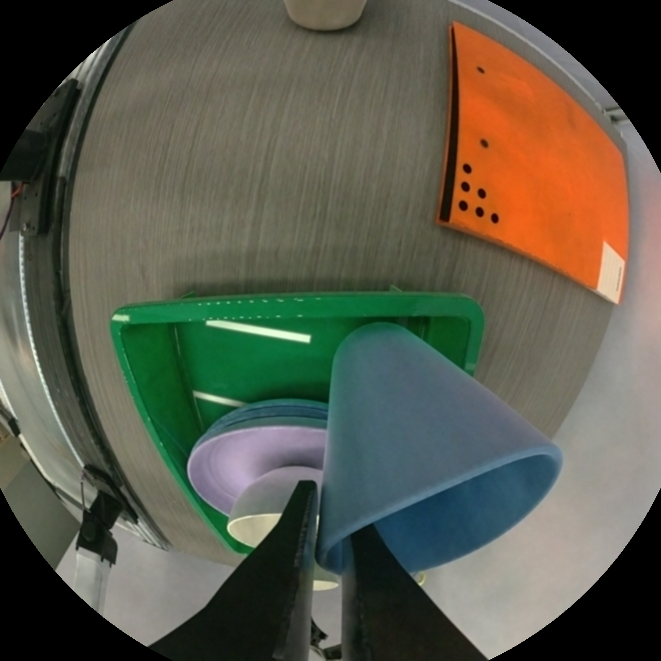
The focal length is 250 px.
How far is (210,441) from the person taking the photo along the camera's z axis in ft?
0.51

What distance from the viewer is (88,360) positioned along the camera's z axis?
0.670ft

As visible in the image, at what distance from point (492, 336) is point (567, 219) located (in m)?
0.14

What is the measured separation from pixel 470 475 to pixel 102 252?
11.68 inches

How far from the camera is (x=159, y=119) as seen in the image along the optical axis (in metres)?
0.13

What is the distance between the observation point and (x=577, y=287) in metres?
0.19

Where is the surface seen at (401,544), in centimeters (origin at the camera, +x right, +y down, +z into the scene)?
(3.3, 9.8, 8.3)

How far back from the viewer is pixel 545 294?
19.3 centimetres

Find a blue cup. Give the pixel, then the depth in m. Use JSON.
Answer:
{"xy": [449, 442], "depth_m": 0.049}

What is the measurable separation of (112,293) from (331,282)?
0.21m

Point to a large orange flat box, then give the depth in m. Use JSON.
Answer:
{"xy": [513, 136], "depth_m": 0.124}

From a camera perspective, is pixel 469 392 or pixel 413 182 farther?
pixel 413 182

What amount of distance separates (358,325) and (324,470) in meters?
0.13

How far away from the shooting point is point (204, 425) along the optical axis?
0.23m

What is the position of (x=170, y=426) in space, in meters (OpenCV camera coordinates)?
(-0.139, 0.083, 0.178)

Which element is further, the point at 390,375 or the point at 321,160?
the point at 321,160

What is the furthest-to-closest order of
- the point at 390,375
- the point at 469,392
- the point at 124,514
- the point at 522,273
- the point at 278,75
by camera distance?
the point at 124,514, the point at 522,273, the point at 278,75, the point at 390,375, the point at 469,392

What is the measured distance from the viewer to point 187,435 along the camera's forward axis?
0.662 ft

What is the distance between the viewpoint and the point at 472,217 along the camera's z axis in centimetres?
14.8
